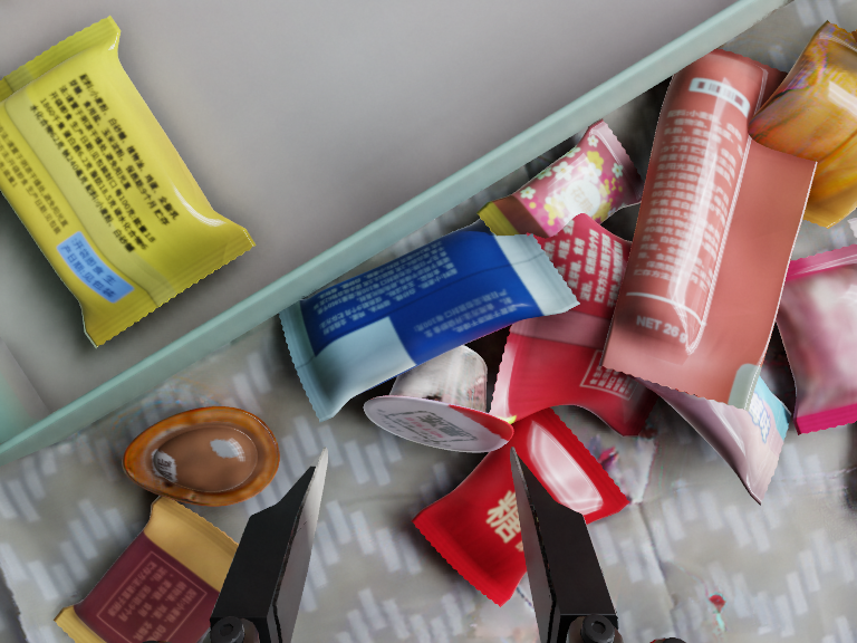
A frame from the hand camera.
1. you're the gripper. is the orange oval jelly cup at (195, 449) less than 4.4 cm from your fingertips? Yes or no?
No.
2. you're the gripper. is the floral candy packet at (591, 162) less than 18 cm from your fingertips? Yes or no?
Yes.
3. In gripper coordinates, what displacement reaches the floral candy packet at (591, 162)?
Right by 5.5 cm, up by 7.6 cm, forward by 5.0 cm.
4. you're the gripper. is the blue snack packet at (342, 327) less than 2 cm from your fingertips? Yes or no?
No.
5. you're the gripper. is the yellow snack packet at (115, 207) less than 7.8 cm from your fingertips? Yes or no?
No.
